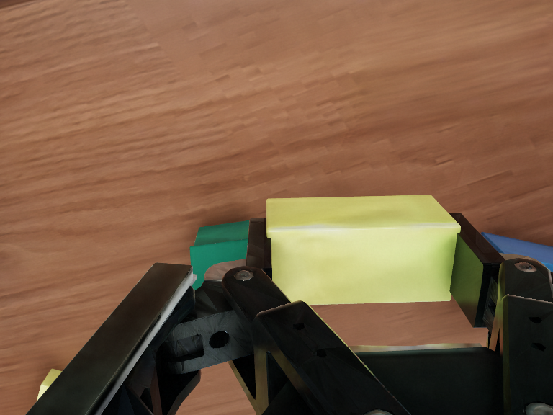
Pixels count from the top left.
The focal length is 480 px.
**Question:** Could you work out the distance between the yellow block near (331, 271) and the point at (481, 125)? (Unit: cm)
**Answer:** 13.9

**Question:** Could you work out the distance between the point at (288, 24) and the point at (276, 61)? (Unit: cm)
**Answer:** 1.7

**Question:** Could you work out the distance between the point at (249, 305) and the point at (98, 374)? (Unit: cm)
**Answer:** 3.6

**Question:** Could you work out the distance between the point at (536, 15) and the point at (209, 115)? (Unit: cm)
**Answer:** 16.1

